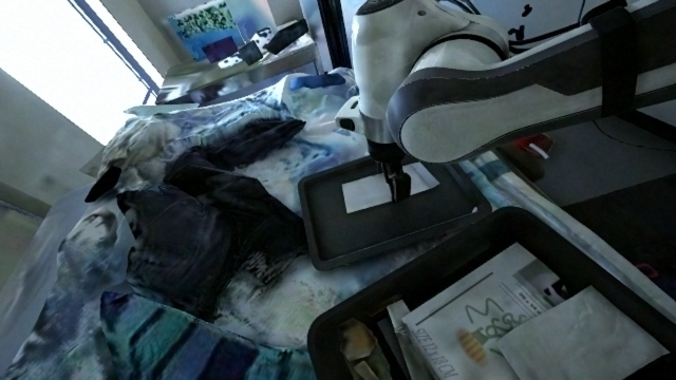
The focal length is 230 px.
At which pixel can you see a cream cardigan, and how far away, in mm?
[139,148], 649 mm

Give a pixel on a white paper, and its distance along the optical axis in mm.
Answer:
(575, 342), 269 mm

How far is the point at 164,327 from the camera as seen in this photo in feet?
1.212

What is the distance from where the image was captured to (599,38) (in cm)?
13.5

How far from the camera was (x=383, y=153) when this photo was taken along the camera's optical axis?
393mm

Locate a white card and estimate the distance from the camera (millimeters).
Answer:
(356, 197), 512 millimeters

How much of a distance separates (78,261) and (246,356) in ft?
1.503

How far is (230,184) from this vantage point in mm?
522

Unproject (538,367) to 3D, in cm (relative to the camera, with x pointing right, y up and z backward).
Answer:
(22.6, -20.1, -26.3)

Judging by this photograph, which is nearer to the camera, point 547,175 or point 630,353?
point 630,353

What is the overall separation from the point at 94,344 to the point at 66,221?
2.159 ft

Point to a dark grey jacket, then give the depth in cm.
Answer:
[195, 265], 43.6 cm

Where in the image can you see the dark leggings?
(220, 155)

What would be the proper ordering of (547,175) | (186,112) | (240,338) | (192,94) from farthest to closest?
(192,94) > (547,175) > (186,112) > (240,338)

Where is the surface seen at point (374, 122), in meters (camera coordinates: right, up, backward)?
(0.053, 0.098, -0.340)

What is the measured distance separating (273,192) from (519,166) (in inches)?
75.29

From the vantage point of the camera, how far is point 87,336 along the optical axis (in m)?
0.410

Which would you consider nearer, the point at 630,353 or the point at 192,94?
the point at 630,353

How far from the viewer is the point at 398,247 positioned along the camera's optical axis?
0.450 m

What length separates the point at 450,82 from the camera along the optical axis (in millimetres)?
184

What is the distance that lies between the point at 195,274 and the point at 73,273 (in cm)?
29.4

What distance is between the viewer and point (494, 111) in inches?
7.06
